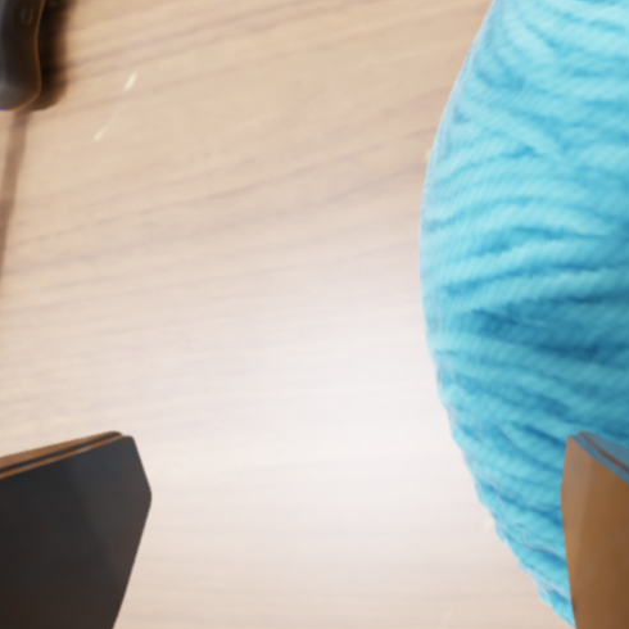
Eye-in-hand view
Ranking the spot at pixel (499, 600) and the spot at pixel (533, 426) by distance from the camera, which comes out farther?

The spot at pixel (499, 600) is farther.

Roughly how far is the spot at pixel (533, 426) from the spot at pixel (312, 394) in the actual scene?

Roughly 11.4 cm in a straight line.

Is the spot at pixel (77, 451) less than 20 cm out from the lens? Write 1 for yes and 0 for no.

1

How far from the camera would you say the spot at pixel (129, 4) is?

Roughly 29.1 cm.

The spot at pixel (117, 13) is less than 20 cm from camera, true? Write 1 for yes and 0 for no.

0

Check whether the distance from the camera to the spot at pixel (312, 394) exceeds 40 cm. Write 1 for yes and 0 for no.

0

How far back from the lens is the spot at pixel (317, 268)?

The camera is 27.1 cm from the spot at pixel (317, 268).

